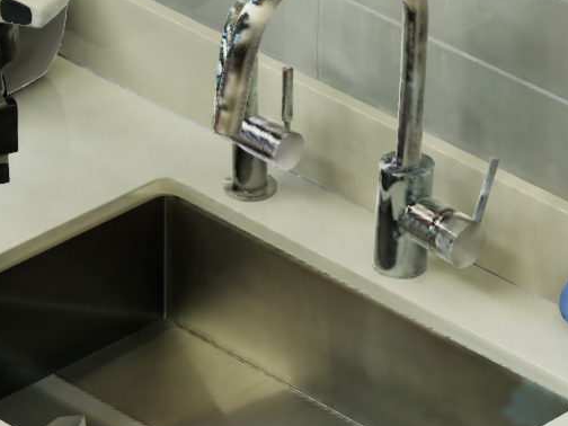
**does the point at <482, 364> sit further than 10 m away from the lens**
no

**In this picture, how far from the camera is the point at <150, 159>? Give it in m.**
4.3

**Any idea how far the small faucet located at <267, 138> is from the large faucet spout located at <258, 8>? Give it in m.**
0.3

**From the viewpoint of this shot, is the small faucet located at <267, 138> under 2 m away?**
no

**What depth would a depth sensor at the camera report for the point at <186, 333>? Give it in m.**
4.3

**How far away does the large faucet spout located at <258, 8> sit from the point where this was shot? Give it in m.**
3.9

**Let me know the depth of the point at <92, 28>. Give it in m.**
4.4

